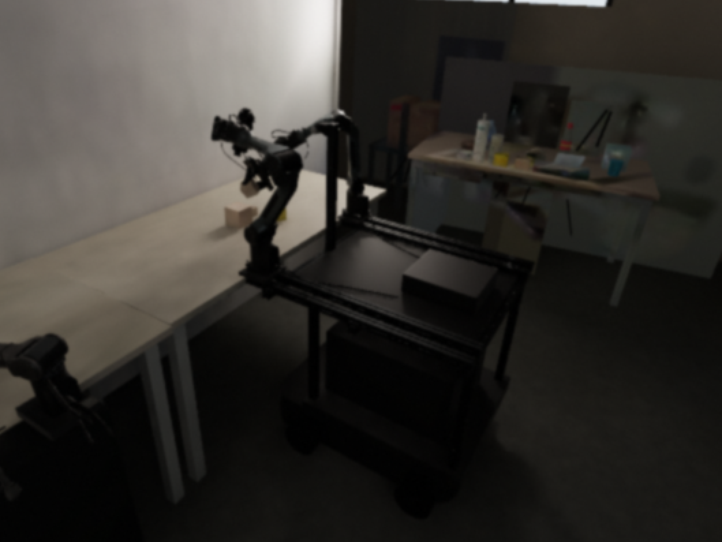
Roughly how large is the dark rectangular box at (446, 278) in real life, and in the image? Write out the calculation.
Real span ≈ 27.5 cm
Opposite edges: (411, 266), (489, 294)
Apparent span = √((489 − 411)² + (294 − 266)²) = 83 px
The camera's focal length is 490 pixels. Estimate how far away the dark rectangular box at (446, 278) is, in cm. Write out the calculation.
Depth = focal length × real span ÷ apparent span = 490 × 27.5 ÷ 83 = 162.3 cm
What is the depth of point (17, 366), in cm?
103.5
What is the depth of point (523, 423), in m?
2.150
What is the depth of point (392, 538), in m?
1.669
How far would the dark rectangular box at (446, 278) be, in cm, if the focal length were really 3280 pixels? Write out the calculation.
Depth = focal length × real span ÷ apparent span = 3280 × 27.5 ÷ 83 = 1086.7 cm
